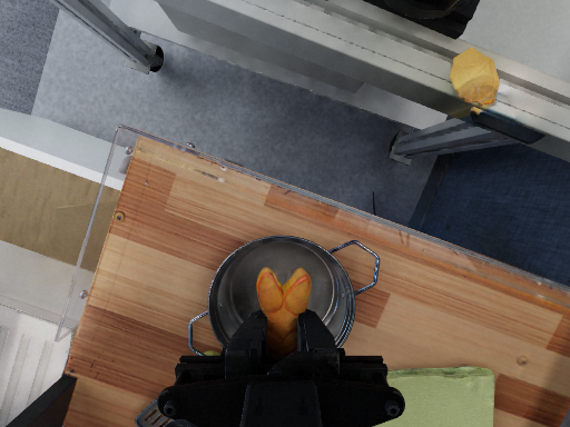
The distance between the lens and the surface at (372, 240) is 9.5 inches.
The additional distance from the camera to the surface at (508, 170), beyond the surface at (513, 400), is 10.7 inches.
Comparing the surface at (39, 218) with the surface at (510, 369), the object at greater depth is the surface at (39, 218).
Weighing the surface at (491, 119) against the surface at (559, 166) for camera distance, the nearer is the surface at (491, 119).
